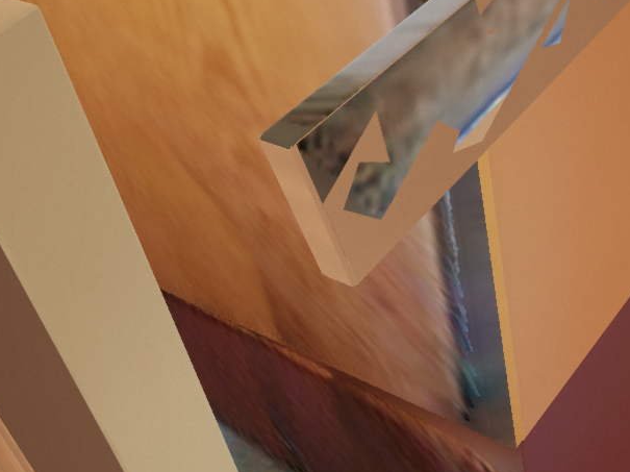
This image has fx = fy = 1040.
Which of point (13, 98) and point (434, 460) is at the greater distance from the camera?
point (434, 460)
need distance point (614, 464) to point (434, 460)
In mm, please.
166
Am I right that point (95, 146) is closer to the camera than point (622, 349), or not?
yes
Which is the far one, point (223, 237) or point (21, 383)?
point (223, 237)
